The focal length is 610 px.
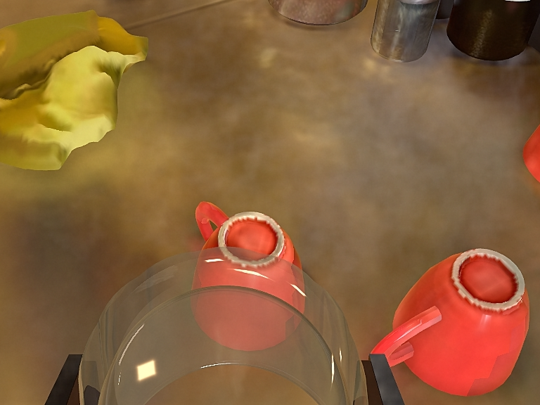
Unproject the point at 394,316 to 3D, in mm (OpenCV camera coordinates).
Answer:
(67, 61, 331)

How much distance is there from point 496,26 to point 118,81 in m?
0.278

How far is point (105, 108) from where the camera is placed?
15.75 inches

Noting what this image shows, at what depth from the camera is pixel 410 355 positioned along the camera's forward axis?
30.7cm

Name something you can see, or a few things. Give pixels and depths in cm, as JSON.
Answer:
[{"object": "red cup", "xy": [453, 329], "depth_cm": 28.3}, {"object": "yellow cloth", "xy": [35, 78], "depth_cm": 40.8}, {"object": "small shaker", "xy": [392, 42], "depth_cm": 46.3}]

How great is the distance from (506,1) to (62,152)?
0.324m

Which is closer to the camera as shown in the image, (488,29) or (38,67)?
(38,67)

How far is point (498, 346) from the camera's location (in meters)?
0.282

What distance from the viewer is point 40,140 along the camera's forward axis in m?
0.376

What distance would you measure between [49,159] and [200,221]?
0.110 m

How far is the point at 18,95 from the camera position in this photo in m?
0.395

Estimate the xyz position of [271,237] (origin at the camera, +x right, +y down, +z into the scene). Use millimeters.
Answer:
(0, 17, 299)

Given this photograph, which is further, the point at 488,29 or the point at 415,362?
the point at 488,29

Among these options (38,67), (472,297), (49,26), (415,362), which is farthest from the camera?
(49,26)

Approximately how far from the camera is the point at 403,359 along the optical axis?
0.306 m

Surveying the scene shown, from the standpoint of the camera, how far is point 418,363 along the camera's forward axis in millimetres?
306

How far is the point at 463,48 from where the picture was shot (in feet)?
1.571

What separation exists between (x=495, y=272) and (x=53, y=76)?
0.295 m
